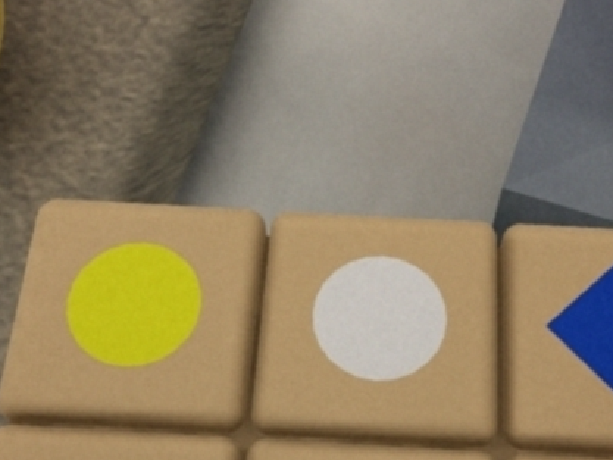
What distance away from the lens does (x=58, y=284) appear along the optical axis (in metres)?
0.080

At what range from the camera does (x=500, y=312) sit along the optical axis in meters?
0.080

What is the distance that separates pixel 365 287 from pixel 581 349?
0.056ft

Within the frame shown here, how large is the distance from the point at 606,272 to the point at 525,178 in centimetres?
11.9

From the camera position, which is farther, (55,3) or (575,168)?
(55,3)

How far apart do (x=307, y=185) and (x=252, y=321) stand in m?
0.213

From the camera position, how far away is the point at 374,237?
3.18 inches

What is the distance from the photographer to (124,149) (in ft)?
0.807

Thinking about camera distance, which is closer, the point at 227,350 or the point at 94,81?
the point at 227,350

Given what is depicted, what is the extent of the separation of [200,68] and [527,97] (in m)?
0.098

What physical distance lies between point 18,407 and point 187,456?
0.013 m

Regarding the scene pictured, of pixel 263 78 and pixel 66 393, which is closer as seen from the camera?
pixel 66 393

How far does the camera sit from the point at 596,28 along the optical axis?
0.696 ft

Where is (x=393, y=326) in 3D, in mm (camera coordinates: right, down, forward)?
(7, 7, 77)

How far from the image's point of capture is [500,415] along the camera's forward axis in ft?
0.249

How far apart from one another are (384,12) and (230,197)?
0.081 metres

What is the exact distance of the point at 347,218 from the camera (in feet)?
0.269

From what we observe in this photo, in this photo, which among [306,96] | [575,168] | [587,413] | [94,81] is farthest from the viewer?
[306,96]

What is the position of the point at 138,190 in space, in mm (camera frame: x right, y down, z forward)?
(-41, -10, 251)

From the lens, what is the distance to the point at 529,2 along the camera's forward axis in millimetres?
321

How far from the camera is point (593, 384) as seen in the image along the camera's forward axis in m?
0.075

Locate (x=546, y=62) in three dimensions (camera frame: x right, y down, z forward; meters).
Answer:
(0.050, -0.035, 0.208)

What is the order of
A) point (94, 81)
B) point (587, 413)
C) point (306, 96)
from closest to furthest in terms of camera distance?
point (587, 413) < point (94, 81) < point (306, 96)
